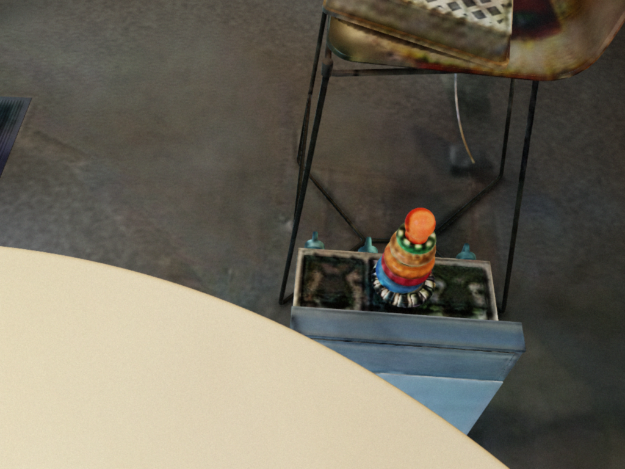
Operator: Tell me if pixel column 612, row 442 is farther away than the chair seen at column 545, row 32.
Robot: yes
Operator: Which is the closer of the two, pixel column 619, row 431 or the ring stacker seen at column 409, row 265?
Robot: the ring stacker seen at column 409, row 265
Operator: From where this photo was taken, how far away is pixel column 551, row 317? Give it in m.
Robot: roughly 1.567 metres
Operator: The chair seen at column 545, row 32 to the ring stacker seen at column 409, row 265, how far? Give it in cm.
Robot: roughly 44.9 centimetres
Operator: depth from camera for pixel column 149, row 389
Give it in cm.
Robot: roughly 29.3 centimetres
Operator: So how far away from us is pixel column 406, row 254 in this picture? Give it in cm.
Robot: roughly 104.5 centimetres
